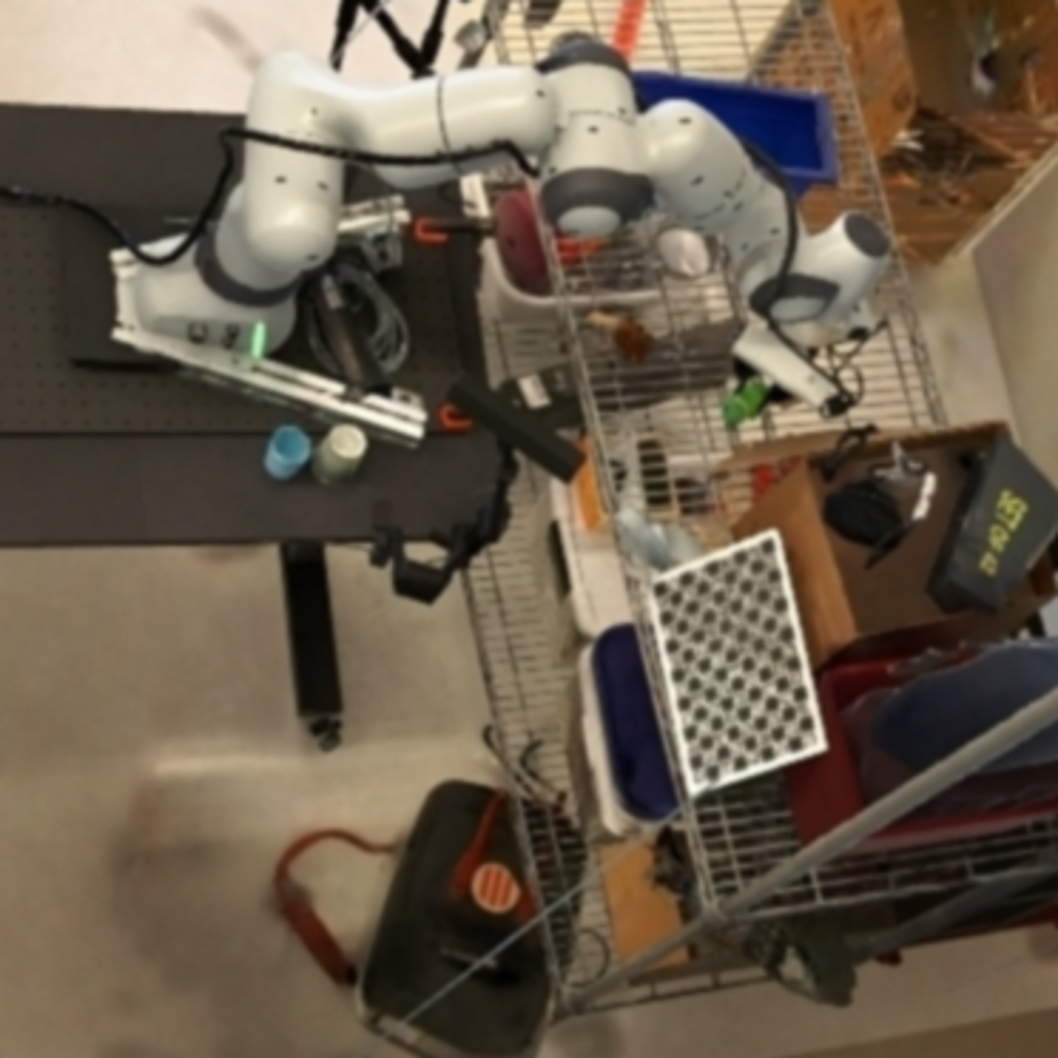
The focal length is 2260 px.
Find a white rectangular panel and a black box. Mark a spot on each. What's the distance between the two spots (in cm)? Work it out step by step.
White rectangular panel: pixel (732, 590), depth: about 289.7 cm
Black box: pixel (1011, 513), depth: about 285.9 cm
Offset across the image: about 36.0 cm
Depth offset = 289.7 - 285.9 = 3.8 cm
Distance = sqrt(offset across the image^2 + depth offset^2) = sqrt(36.0^2 + 3.8^2) = 36.2 cm
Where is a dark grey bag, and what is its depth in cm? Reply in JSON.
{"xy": [450, 840], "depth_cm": 348.2}
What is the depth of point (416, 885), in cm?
344.7
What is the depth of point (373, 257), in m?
2.922
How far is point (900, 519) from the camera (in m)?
2.841
